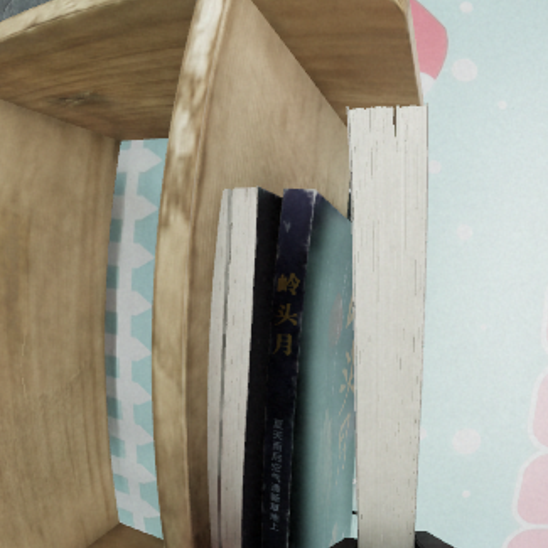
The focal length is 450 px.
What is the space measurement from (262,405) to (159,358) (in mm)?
41

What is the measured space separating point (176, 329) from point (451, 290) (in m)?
0.374

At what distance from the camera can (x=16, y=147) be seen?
11.27 inches

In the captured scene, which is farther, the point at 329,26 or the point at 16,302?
the point at 16,302

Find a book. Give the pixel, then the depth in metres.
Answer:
(400, 289), 0.071 metres

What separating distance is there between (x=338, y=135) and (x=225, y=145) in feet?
0.487

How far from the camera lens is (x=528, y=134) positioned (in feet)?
1.336

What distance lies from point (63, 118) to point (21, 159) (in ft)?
0.158

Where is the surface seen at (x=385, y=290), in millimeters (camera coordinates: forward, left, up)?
(72, -18, -3)

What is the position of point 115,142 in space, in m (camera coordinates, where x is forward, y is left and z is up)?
(0.385, 0.148, 0.116)

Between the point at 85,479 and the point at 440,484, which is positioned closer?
the point at 85,479

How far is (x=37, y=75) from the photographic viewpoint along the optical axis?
22.3 centimetres

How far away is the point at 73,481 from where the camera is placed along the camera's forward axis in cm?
35.4

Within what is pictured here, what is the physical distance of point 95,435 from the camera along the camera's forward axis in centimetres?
38.6

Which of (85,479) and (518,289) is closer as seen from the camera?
(85,479)

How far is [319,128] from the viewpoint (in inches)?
9.36

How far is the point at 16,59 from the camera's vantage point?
199mm

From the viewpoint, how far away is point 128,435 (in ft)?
1.938
